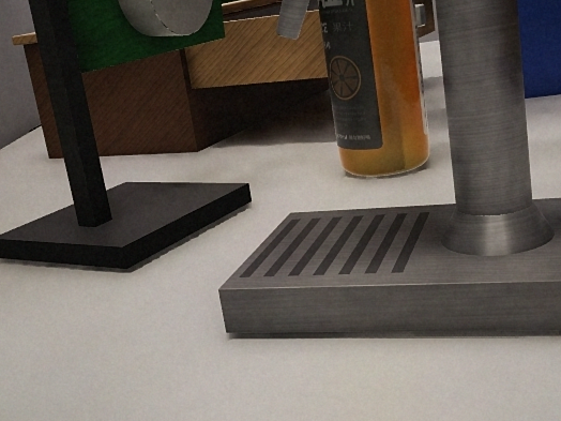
- the orange juice bottle at x=379, y=114 z distance from camera (centimeters): 45.3
- front-most of the tap at x=333, y=273, the spot at pixel x=134, y=75: tap at x=333, y=273
- how much farther the spot at pixel x=157, y=68 is than the spot at pixel x=475, y=173 (centimeters): 33.0
- closest between the spot at pixel x=384, y=329 and the spot at pixel x=112, y=265: spot at pixel x=384, y=329
- the spot at pixel x=301, y=285 observed depth (centimeters): 27.6
- range to the spot at pixel x=286, y=304 (centimeters): 27.9
- measured distance the orange juice bottle at x=379, y=114 to the tap at x=333, y=273 (centimeters): 18.9
